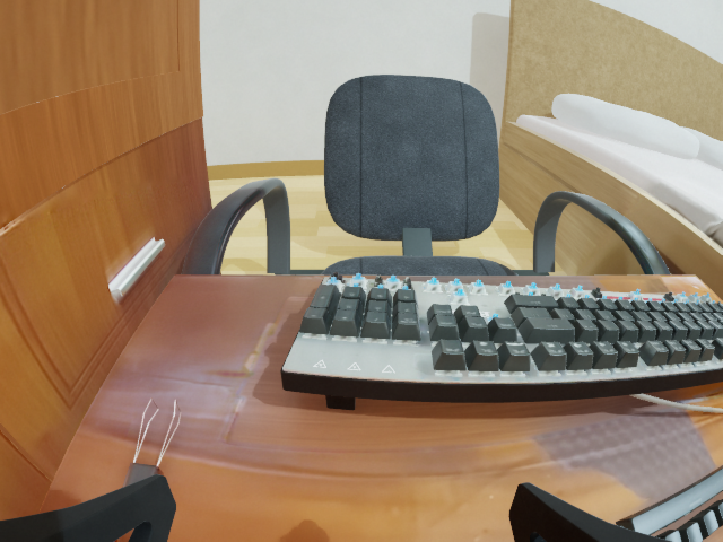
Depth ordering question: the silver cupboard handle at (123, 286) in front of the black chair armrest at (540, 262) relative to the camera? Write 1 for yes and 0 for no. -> 1
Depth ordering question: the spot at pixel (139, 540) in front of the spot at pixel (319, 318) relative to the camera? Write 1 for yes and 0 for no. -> 1
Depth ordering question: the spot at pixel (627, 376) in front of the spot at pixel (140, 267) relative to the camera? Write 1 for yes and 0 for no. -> 1
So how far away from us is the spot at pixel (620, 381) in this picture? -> 6.9 inches
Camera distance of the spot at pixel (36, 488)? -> 6.5 inches
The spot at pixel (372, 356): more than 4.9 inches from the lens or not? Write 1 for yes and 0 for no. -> 1
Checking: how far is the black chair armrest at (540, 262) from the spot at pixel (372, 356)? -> 28.0 inches
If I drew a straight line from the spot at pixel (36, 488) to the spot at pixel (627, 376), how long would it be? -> 17.6 inches
